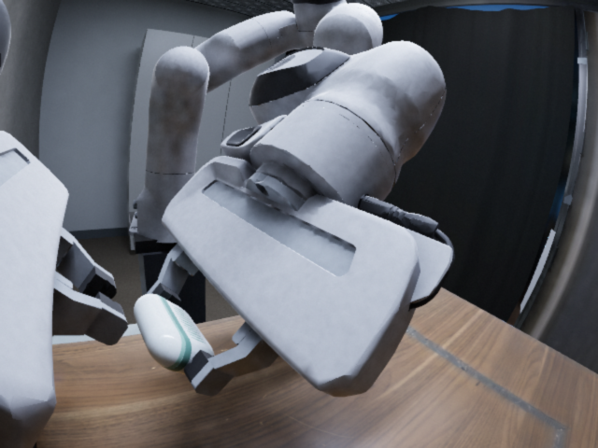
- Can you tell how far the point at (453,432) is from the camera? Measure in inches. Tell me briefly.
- 9 inches from the camera.
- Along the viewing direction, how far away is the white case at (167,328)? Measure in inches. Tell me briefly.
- Depth: 5 inches.
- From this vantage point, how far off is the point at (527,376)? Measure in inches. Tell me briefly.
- The camera is 11 inches from the point at (527,376).
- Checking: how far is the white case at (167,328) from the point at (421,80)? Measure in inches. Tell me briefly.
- Close to 9 inches.
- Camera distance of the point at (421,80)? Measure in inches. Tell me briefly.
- It's about 7 inches away.
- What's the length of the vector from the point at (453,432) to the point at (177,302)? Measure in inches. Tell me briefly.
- Roughly 12 inches.
